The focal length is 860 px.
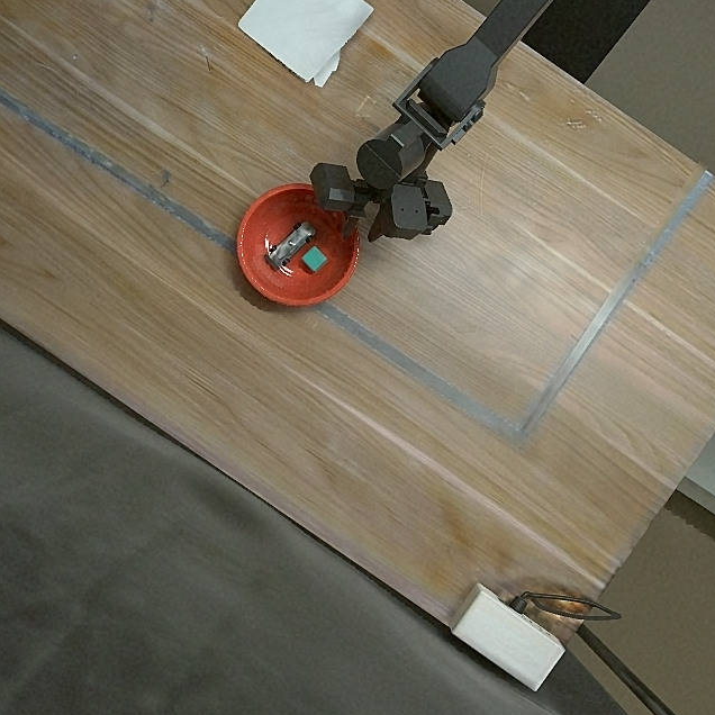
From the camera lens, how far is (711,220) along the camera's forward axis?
1212 millimetres

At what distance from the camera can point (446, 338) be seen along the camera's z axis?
120.6 centimetres

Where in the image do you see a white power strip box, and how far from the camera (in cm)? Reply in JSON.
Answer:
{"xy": [505, 642], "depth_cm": 115.2}

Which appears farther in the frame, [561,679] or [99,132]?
[561,679]

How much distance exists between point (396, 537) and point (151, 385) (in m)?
0.40

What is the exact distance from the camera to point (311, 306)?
3.957 ft

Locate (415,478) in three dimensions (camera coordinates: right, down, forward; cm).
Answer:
(8.1, 16.9, 120.2)

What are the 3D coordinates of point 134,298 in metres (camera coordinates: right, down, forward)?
(-0.312, -0.083, 1.205)

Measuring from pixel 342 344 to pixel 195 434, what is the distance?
24.1 cm

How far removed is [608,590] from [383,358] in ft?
3.85

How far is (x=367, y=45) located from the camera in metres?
1.22

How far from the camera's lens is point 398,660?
2.699 ft

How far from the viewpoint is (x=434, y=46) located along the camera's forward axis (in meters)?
1.22

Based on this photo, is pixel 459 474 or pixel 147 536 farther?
pixel 459 474

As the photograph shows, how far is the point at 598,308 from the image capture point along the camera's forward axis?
120.8 centimetres

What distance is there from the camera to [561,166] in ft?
3.98

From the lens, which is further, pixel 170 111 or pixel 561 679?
pixel 561 679

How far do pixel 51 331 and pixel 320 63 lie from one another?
1.739 ft
